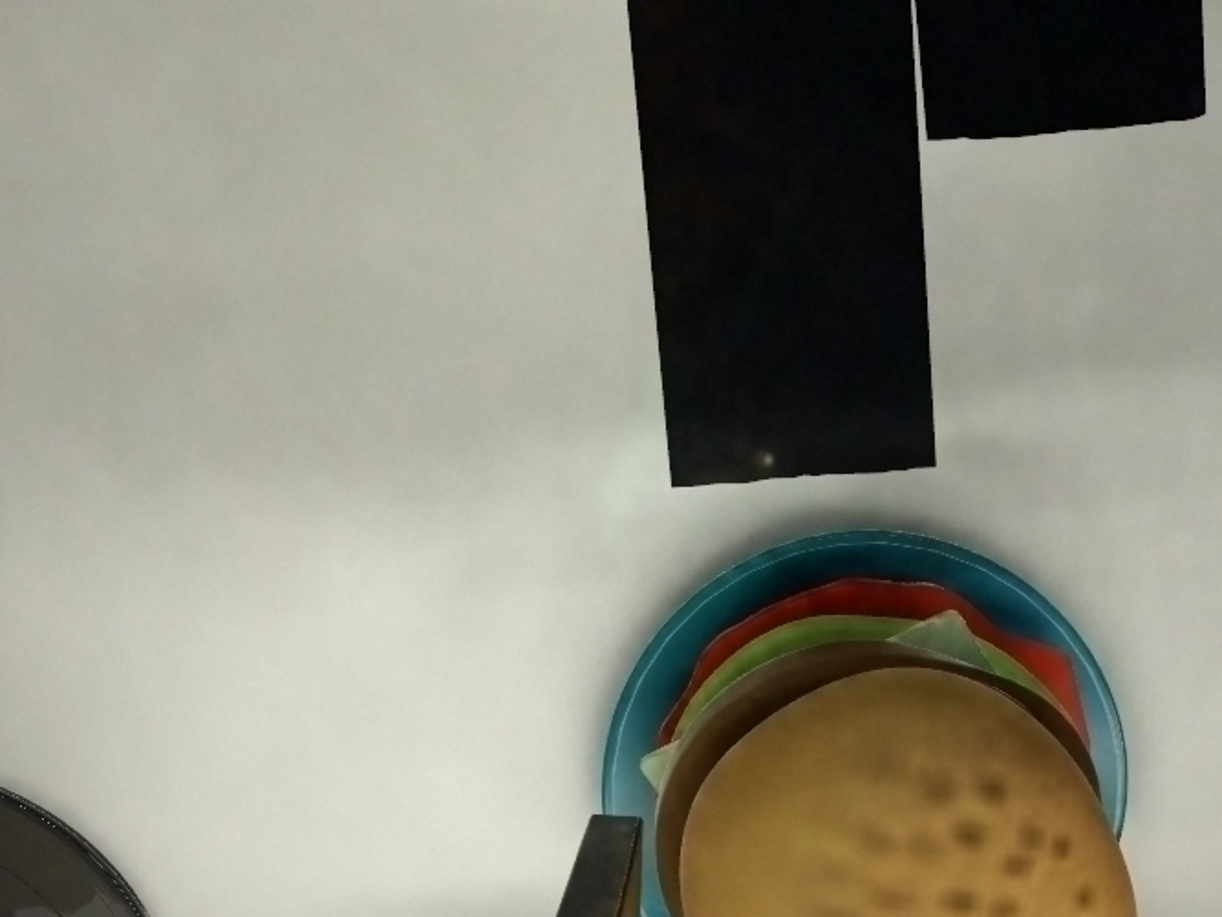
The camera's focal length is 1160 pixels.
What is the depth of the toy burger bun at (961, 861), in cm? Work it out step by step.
Actual size ≈ 6.3 cm
Edge pixels: (680, 861), (1125, 861)
Size in pixels = 1125 − 680 = 445 px
Depth = focal length × actual size / size in pixels = 1160 × 6.3 / 445 = 16.4 cm
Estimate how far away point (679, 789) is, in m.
0.18
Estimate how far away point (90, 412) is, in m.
0.22
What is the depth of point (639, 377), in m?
0.21
